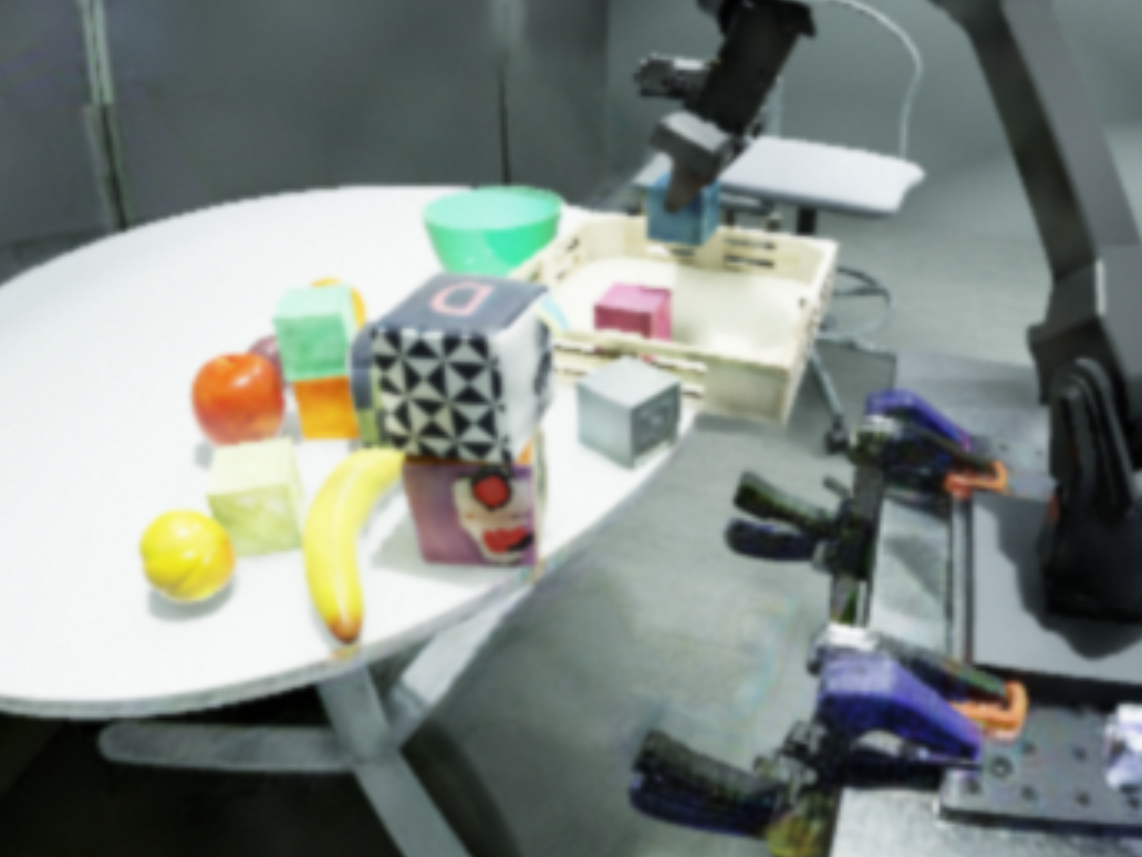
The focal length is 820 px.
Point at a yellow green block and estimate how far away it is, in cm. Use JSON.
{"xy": [237, 489], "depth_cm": 45.0}
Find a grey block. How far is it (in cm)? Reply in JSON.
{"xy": [612, 423], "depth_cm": 57.5}
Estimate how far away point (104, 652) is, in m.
0.39
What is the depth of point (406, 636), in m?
0.44
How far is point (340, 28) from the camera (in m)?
1.66
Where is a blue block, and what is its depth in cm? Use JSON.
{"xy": [678, 227], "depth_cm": 75.2}
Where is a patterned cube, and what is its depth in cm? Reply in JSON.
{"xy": [479, 330], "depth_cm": 41.2}
